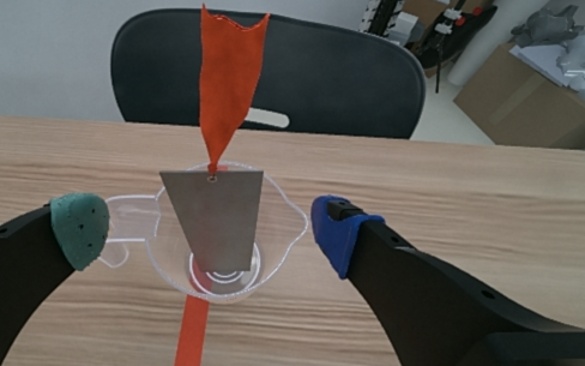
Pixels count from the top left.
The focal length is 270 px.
Please tell me the depth of the grey metal plate at pixel [225, 240] as seen from the camera. A rough figure will do. 17 cm
Check: point [518, 22] nearer than 300 cm to camera? Yep
Give me the depth of point [459, 70]. A rough figure will do. 171 cm
Between the grey metal plate at pixel [225, 240] and point [518, 22], how far is it? A rough figure will do. 181 cm
What's the range from the camera to point [319, 73]? A rough figure will do. 40 cm
